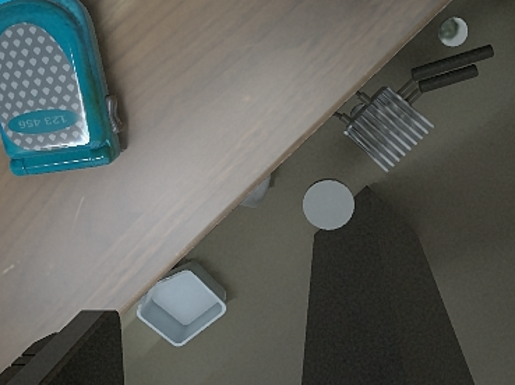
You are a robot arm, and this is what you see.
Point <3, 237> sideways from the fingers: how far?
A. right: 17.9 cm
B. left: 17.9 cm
B
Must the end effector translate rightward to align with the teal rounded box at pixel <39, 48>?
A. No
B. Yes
A
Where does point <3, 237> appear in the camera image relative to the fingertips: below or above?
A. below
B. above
B
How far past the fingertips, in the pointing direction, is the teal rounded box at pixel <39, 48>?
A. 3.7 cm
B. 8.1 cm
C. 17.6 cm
C
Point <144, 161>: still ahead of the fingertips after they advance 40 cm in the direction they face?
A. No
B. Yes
A
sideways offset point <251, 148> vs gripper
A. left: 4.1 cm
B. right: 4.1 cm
A
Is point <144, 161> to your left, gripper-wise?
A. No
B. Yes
B
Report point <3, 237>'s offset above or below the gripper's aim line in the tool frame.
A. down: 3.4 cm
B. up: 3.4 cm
A
